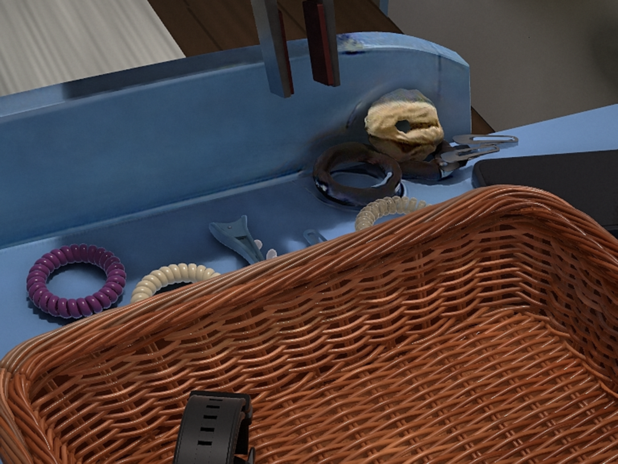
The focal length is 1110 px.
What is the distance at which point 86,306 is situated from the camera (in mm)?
575

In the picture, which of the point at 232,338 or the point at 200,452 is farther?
the point at 232,338

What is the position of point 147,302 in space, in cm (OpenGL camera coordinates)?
(-7.2, -3.1, -49.4)

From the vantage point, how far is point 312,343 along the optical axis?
53.1 cm

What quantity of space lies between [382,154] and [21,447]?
0.321 meters

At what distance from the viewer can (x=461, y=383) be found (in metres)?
0.534

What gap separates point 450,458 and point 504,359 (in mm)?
68

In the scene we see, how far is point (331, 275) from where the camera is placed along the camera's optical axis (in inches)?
20.86

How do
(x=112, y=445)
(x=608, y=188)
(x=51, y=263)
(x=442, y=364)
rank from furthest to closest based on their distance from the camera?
(x=608, y=188) → (x=51, y=263) → (x=442, y=364) → (x=112, y=445)

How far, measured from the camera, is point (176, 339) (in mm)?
503

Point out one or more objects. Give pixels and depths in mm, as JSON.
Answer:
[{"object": "cream hair tie", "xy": [397, 142], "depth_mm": 669}, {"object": "brown hair tie", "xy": [341, 152], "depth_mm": 679}, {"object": "purple coil ring", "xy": [77, 254], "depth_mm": 607}, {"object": "black smartwatch", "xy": [211, 428], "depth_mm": 432}, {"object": "blue hair clip", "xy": [242, 238], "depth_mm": 620}]

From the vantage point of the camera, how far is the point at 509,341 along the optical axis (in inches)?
21.86

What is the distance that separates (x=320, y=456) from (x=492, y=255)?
0.470 feet

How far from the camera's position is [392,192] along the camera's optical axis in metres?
0.656

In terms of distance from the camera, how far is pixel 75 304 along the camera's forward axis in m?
0.574

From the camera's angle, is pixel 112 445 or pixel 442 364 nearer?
pixel 112 445

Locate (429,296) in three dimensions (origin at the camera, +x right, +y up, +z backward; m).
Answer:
(0.060, -0.032, -0.554)

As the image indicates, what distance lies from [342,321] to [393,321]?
1.14 inches
